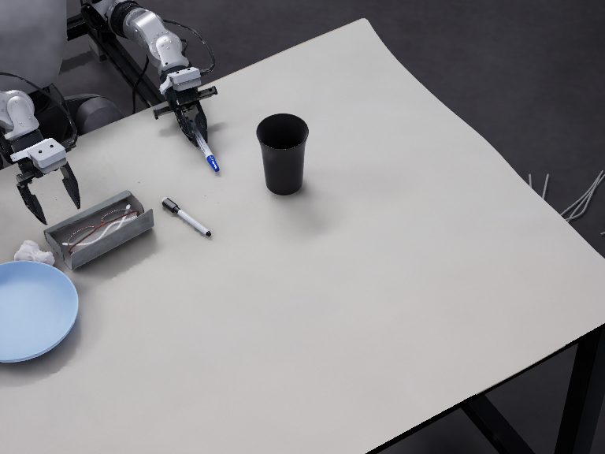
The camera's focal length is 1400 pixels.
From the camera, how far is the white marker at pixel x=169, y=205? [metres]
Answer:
around 2.30 meters
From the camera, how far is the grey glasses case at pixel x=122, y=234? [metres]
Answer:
around 2.23 meters
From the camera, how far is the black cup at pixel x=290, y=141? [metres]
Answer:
around 2.32 meters
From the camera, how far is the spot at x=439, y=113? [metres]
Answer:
around 2.45 meters
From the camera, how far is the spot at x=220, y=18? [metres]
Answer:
around 3.86 meters
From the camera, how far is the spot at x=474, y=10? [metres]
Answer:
around 3.86 meters
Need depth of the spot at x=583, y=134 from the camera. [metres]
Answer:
around 3.54 meters
